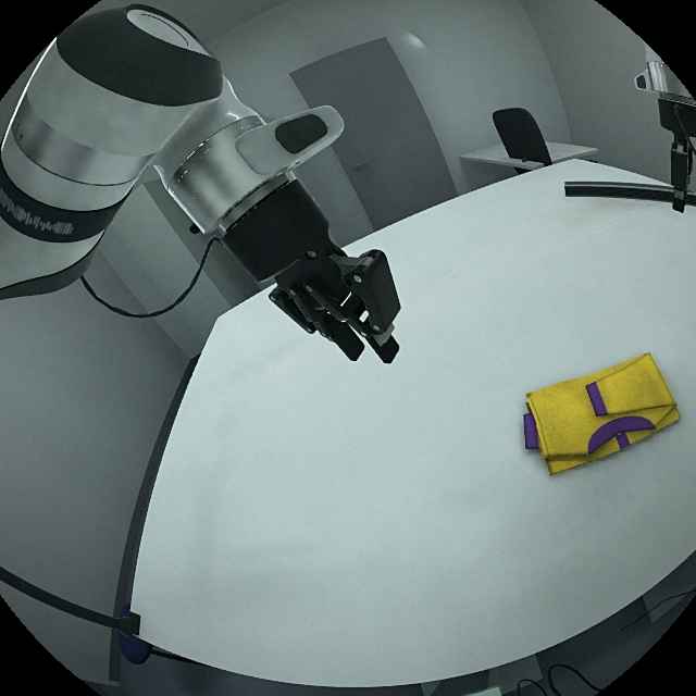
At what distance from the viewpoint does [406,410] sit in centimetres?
56.5

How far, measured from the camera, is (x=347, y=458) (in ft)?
1.785

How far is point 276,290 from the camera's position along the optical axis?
0.886ft

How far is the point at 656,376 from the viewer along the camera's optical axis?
304 mm

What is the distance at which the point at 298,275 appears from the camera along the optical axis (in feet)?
0.736

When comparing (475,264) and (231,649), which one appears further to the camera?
(475,264)

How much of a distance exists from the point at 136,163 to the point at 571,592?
57.2 cm

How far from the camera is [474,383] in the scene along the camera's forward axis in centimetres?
53.1

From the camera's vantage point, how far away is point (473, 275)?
777mm

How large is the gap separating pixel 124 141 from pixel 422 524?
519mm

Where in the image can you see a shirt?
(611, 408)

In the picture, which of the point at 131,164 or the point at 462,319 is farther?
the point at 462,319

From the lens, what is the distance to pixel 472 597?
26.9 cm

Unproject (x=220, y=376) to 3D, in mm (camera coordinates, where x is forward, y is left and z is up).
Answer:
(1042, 485, -109)

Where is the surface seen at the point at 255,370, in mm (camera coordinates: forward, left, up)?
(951, 312, -75)

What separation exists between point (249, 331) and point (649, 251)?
58.31 inches

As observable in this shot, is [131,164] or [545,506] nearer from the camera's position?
[131,164]

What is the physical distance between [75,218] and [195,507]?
747 mm
